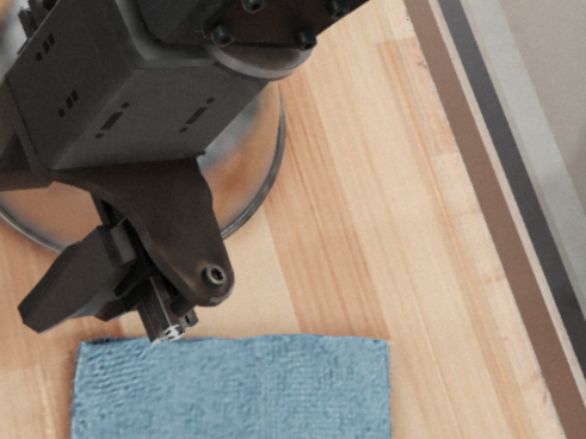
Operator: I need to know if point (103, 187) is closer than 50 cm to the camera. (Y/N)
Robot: Y
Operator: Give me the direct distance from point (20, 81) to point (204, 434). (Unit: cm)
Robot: A straight line from point (20, 81) to point (204, 434) would be 18.2 cm long.
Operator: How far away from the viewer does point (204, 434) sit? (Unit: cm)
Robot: Along the camera's viewing axis, point (204, 434) is 47.5 cm out.
